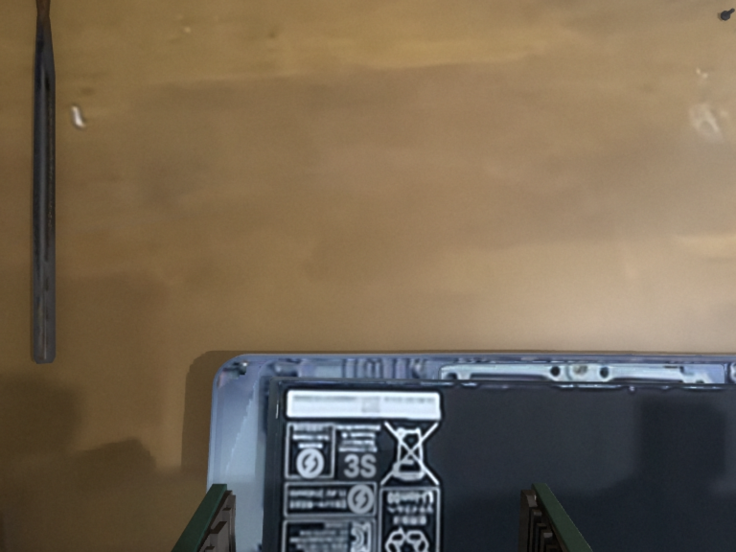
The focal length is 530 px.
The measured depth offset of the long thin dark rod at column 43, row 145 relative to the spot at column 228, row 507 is two inches.
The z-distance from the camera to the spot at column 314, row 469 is seven inches.
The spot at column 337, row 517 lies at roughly seven inches from the camera.
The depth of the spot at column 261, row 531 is seven inches.
